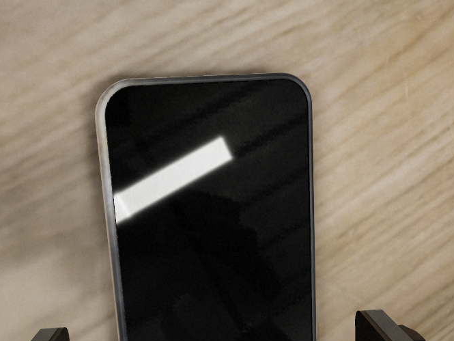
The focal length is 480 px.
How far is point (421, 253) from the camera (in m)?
0.221
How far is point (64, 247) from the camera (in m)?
0.174
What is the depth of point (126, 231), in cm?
16.5
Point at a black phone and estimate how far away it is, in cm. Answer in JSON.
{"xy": [250, 210], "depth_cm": 17.8}
